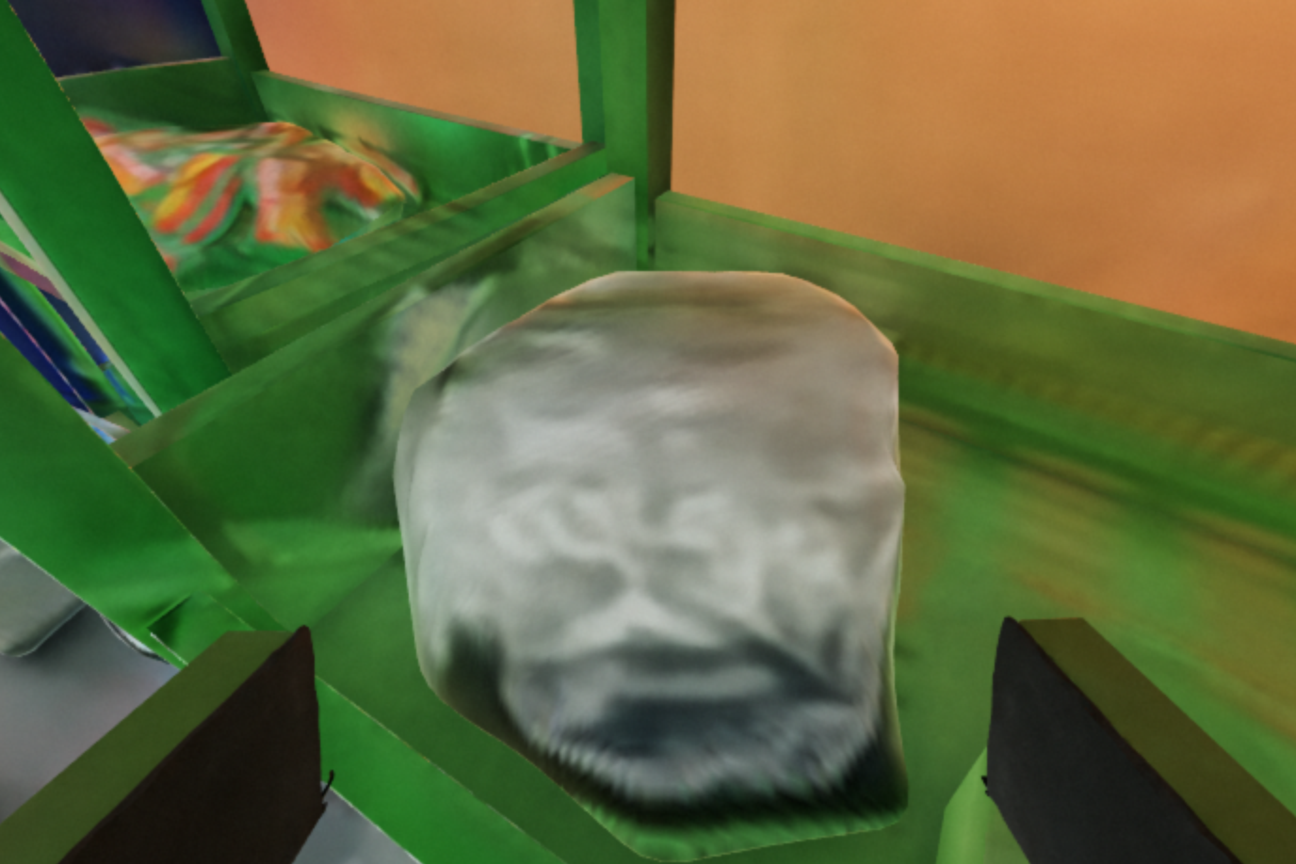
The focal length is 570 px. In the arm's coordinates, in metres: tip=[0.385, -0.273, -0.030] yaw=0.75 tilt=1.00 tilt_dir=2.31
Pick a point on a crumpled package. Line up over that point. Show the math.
Crumpled package: at (630, 432)
Spot straight below the gripper: (650, 712)
Gap right in the picture ≈ -0.004 m
Gap up in the picture ≈ 0.034 m
Picture right, in the arm's axes = (cos(yaw), sin(yaw)) = (cos(0.75), sin(0.75)) = (0.732, 0.682)
Picture up, in the arm's axes = (-sin(yaw), cos(yaw)) = (-0.682, 0.732)
Move = gap right × picture right + gap up × picture up = -0.004 × (0.732, 0.682) + 0.034 × (-0.682, 0.732) = (-0.026, 0.022) m
Goal = tip + move = (0.385, -0.273) + (-0.026, 0.022) = (0.359, -0.251) m
Distance to move = √((-0.026)² + 0.022²) = 0.034 m
Lined up before moving (within 0.02 m)? 0.034 ≥ 0.02, so no
